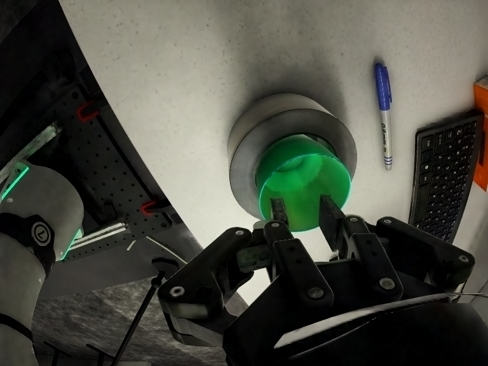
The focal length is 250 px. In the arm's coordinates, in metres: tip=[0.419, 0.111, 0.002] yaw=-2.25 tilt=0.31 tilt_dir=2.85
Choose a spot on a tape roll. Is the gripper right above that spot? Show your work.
Tape roll: pixel (246, 131)
Spot straight below the gripper: (272, 148)
Gap right in the picture ≈ -0.030 m
Gap up in the picture ≈ 0.039 m
Picture right, in the arm's axes = (cos(yaw), sin(yaw)) = (cos(-2.25), sin(-2.25)) = (-0.628, -0.778)
Picture up, in the arm's axes = (-sin(yaw), cos(yaw)) = (0.778, -0.628)
Move = gap right * picture right + gap up * picture up = -0.030 * (-0.628, -0.778) + 0.039 * (0.778, -0.628) = (0.049, -0.001) m
Target = tip + move = (0.419, 0.111) + (0.049, -0.001) = (0.468, 0.110) m
Distance to move = sqrt(0.049^2 + (-0.001)^2) = 0.049 m
Lined up (within 0.02 m)? 0.049 >= 0.02, so no
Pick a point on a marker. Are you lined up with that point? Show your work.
Marker: pixel (386, 114)
Spot straight below the gripper: (272, 148)
Gap right in the picture ≈ 0.125 m
Gap up in the picture ≈ 0.036 m
Picture right, in the arm's axes = (cos(yaw), sin(yaw)) = (cos(-2.25), sin(-2.25)) = (-0.628, -0.778)
Picture up, in the arm's axes = (-sin(yaw), cos(yaw)) = (0.778, -0.628)
Move = gap right * picture right + gap up * picture up = 0.125 * (-0.628, -0.778) + 0.036 * (0.778, -0.628) = (-0.050, -0.120) m
Target = tip + move = (0.419, 0.111) + (-0.050, -0.120) = (0.369, -0.009) m
Distance to move = sqrt((-0.050)^2 + (-0.120)^2) = 0.130 m
Lined up (within 0.02 m)? 0.130 >= 0.02, so no
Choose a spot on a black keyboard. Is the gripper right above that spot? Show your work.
Black keyboard: pixel (440, 190)
Spot straight below the gripper: (272, 148)
Gap right in the picture ≈ 0.270 m
Gap up in the picture ≈ -0.086 m
Picture right, in the arm's axes = (cos(yaw), sin(yaw)) = (cos(-2.25), sin(-2.25)) = (-0.628, -0.778)
Picture up, in the arm's axes = (-sin(yaw), cos(yaw)) = (0.778, -0.628)
Move = gap right * picture right + gap up * picture up = 0.270 * (-0.628, -0.778) + (-0.086) * (0.778, -0.628) = (-0.236, -0.156) m
Target = tip + move = (0.419, 0.111) + (-0.236, -0.156) = (0.183, -0.045) m
Distance to move = sqrt((-0.236)^2 + (-0.156)^2) = 0.283 m
Lined up (within 0.02 m)? 0.283 >= 0.02, so no
